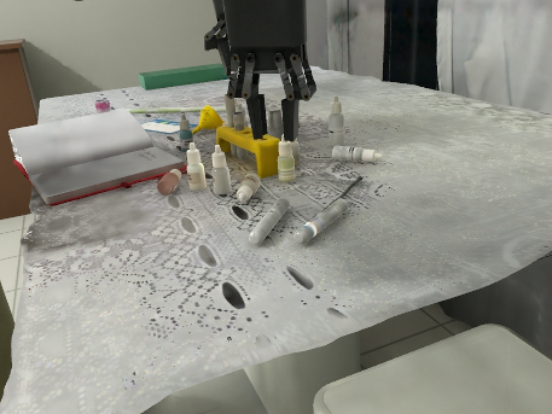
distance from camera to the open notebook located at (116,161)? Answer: 0.814m
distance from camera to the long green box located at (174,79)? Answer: 1.571m
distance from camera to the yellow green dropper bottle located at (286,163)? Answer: 0.688m
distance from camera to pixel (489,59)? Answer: 1.230m
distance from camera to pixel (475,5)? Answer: 1.224m
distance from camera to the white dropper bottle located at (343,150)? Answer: 0.760m
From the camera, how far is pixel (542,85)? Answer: 1.097m
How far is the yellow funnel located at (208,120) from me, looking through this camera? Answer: 0.981m
